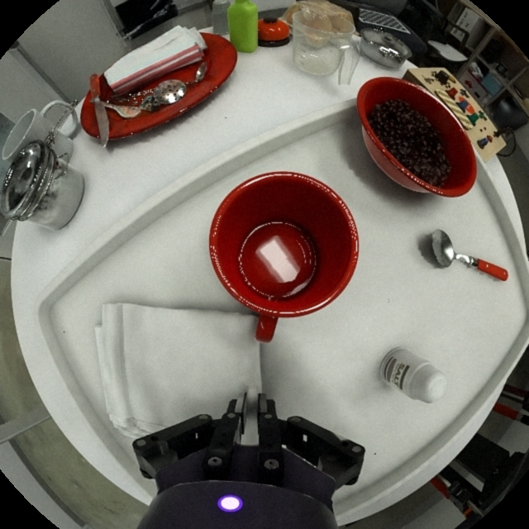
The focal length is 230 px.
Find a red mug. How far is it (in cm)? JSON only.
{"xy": [269, 258], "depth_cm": 21.0}
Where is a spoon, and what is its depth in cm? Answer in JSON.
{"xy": [440, 251], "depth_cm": 21.0}
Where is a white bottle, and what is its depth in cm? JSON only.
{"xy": [405, 376], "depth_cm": 15.8}
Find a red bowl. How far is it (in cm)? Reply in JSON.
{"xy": [465, 180], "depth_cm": 17.3}
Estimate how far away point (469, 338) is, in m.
0.203
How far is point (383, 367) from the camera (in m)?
0.195
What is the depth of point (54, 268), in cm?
21.8
